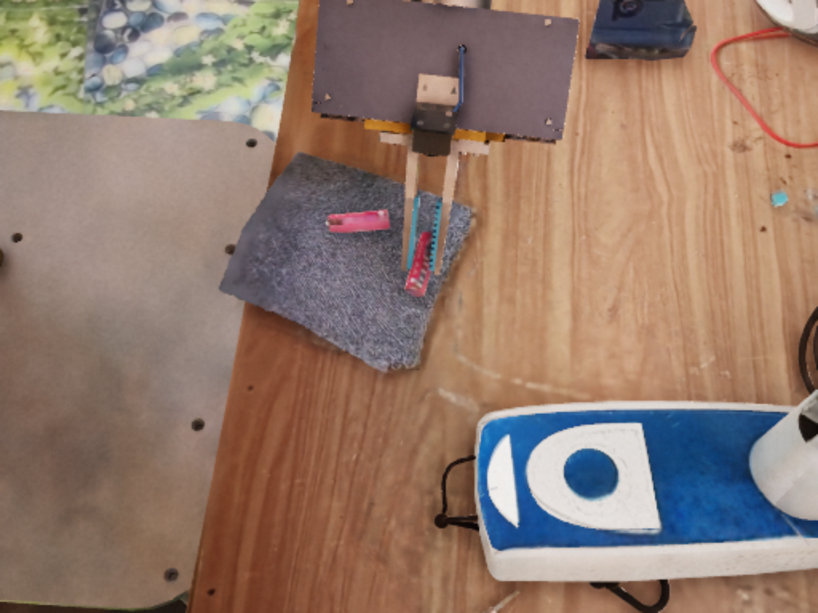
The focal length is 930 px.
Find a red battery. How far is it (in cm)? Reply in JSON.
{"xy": [382, 224], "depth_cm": 67.8}
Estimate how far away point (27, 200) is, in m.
0.998
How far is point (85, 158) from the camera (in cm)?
102.4
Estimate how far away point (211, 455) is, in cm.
85.9
